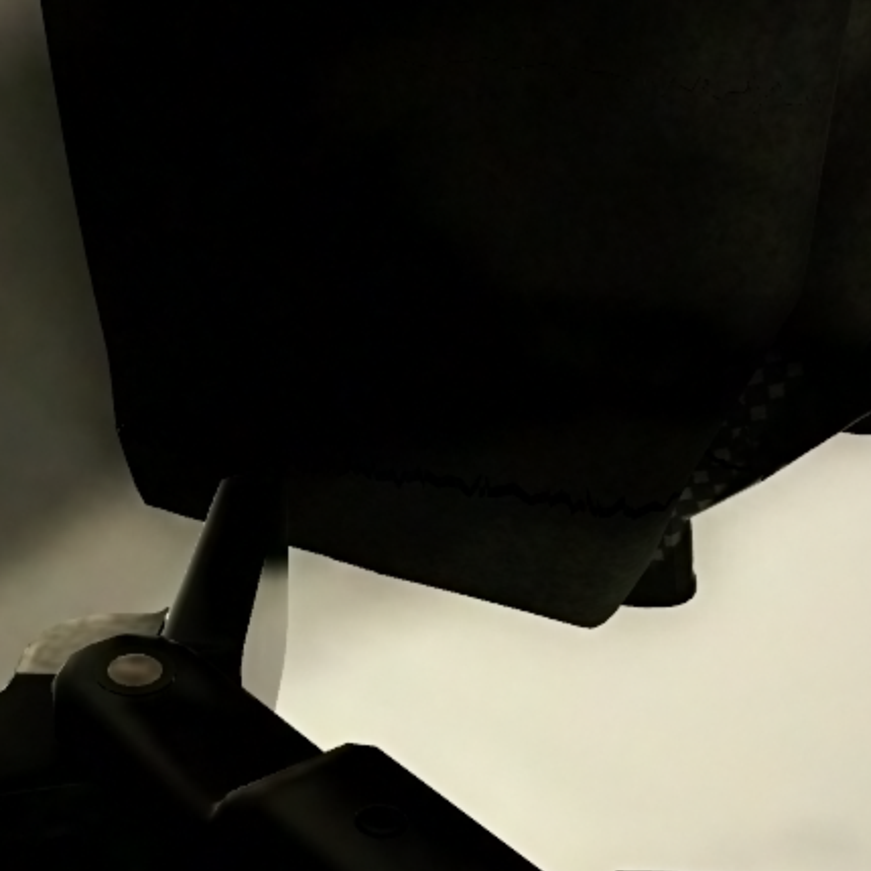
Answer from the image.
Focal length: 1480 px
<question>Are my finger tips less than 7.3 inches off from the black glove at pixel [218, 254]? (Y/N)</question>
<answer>Y.</answer>
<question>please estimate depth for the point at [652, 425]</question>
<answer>8.4 inches.</answer>
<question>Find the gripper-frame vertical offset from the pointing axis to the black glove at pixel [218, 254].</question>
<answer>Up 0.6 inches.</answer>
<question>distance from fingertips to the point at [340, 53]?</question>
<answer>3.1 inches.</answer>
